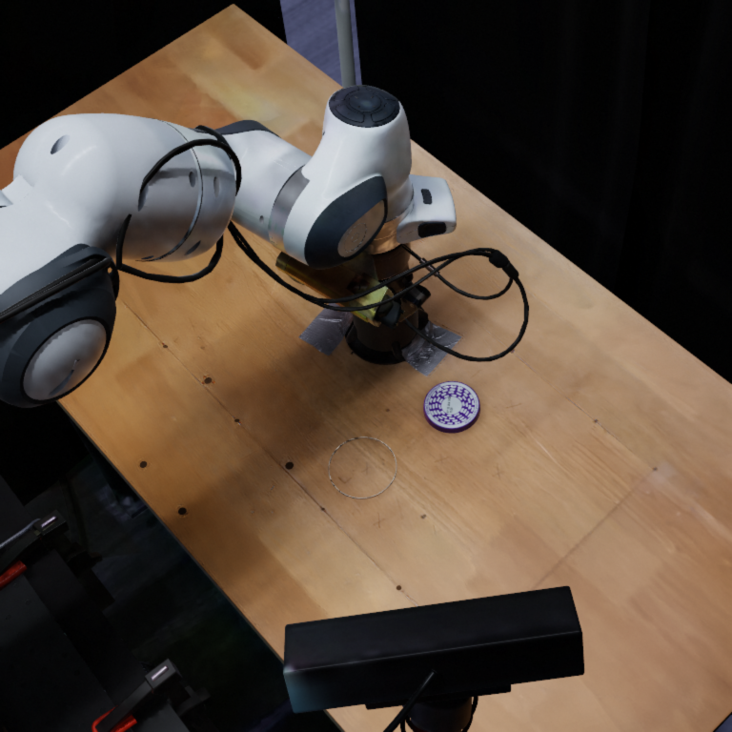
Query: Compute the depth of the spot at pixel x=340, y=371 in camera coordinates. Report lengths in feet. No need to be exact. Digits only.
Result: 5
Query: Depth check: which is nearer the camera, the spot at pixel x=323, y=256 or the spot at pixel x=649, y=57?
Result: spot at pixel x=323, y=256
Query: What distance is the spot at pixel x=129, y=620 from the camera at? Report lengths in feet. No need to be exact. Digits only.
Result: 7
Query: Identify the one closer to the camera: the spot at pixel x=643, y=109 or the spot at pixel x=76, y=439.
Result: spot at pixel x=643, y=109
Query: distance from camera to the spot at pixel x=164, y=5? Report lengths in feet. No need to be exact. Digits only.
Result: 6
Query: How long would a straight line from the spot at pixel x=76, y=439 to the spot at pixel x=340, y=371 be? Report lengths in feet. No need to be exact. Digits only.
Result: 3
